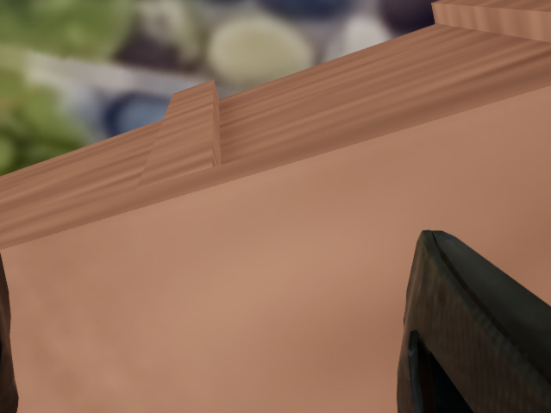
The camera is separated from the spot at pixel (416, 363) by 9.2cm.
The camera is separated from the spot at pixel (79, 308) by 15.5cm.
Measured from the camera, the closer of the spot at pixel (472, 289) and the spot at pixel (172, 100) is the spot at pixel (472, 289).
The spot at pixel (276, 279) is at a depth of 15.7cm.
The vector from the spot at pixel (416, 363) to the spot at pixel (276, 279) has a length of 6.7cm.
